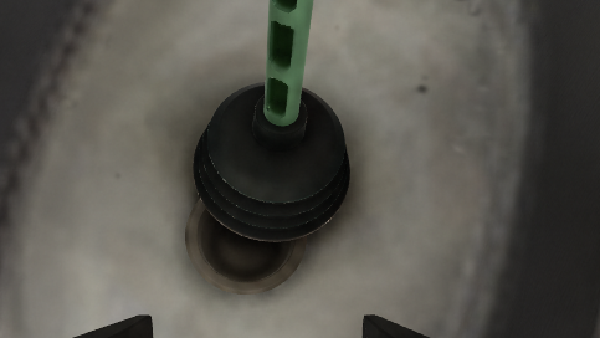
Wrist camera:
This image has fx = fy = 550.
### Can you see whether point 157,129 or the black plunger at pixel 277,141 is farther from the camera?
point 157,129

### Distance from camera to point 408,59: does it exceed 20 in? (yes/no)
No.

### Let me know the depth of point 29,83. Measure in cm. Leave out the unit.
31.9

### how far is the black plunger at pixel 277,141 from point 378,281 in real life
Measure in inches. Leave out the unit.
4.3

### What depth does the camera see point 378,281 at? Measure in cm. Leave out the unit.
32.5

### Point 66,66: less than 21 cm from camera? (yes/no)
No.

